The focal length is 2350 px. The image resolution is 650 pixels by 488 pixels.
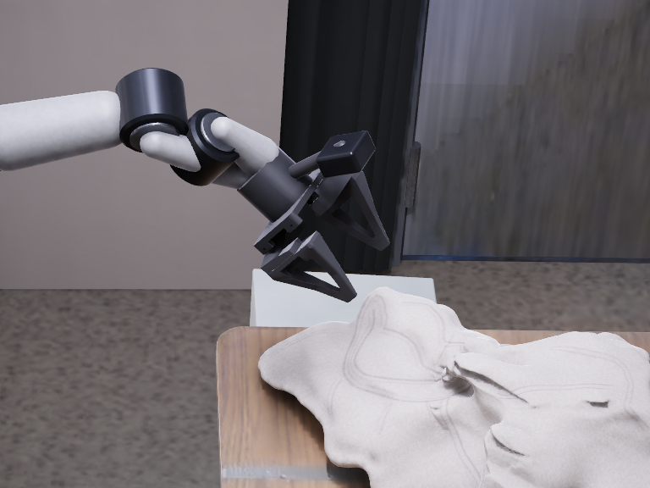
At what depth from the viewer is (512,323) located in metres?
3.83

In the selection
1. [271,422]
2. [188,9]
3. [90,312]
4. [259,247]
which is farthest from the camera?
[90,312]

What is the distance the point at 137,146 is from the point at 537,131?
5.643 feet

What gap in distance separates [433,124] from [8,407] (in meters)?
0.81

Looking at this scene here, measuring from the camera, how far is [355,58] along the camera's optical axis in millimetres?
3619

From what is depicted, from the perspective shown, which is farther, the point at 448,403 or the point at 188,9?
the point at 188,9

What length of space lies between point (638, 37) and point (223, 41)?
2.175 feet

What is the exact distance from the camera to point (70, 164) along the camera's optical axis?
3674 mm

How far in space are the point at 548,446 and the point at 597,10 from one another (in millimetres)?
1599

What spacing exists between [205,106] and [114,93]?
1460 mm

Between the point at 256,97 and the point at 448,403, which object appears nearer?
the point at 448,403

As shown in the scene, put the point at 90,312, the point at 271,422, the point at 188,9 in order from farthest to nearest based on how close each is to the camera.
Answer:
the point at 90,312 → the point at 188,9 → the point at 271,422

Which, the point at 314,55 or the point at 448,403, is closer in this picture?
the point at 448,403

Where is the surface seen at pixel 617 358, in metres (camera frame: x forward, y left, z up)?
(2.244, -0.280, -0.110)

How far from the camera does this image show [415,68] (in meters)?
3.68

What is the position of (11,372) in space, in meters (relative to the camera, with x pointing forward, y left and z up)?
(3.668, 0.490, -0.201)

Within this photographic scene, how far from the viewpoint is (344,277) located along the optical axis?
7.179 feet

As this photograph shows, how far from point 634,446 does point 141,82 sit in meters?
0.57

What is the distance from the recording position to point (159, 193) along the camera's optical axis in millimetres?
3722

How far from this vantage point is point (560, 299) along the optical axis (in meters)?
3.89

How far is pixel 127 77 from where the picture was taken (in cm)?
215.5

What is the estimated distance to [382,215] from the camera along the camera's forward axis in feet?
12.53

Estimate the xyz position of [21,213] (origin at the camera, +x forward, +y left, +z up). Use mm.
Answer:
(3727, 482, 48)
